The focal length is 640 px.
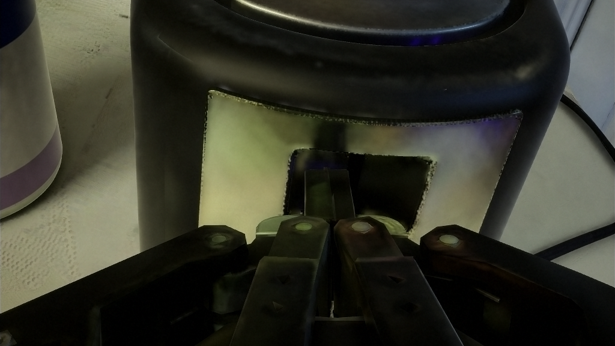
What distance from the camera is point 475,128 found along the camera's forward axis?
0.178m

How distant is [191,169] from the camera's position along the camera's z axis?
0.194 metres

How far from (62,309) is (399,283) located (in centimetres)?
5.8

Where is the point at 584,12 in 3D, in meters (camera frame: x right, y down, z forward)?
(0.295, -0.171, 0.683)

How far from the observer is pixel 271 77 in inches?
6.69

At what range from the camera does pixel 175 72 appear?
0.580ft

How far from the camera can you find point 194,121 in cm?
18.2

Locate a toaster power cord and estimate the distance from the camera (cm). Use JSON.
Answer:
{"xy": [560, 248], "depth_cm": 39.0}

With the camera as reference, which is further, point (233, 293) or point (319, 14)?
point (319, 14)

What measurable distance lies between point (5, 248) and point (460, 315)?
0.950 feet

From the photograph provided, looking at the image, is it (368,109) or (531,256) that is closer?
(531,256)

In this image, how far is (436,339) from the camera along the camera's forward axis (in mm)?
95

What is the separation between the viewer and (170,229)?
21.8cm

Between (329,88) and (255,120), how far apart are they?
2.2 centimetres

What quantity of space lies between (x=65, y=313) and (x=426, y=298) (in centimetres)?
6.1

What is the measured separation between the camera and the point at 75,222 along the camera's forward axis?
1.205ft

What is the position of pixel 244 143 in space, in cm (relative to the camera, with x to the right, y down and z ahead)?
(-1.8, -0.8, 17.9)

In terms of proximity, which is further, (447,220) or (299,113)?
(447,220)
